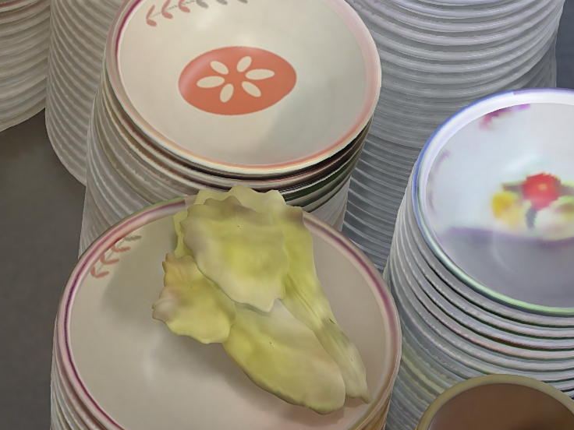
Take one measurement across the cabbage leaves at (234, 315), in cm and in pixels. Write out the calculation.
Real size ≈ 6.9 cm
Opposite edges: (186, 335), (320, 282)
Apparent size = sqrt((320 - 186)^2 + (335 - 282)^2) = 144 px
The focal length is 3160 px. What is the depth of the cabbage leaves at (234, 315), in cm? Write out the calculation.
Distance = focal length * real size / apparent size = 3160 * 6.9 / 144 = 151.4 cm
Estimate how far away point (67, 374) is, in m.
1.407
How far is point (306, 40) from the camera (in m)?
1.547
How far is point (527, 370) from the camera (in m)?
1.436
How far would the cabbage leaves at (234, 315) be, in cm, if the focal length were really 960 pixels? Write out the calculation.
Distance = focal length * real size / apparent size = 960 * 6.9 / 144 = 46.0 cm
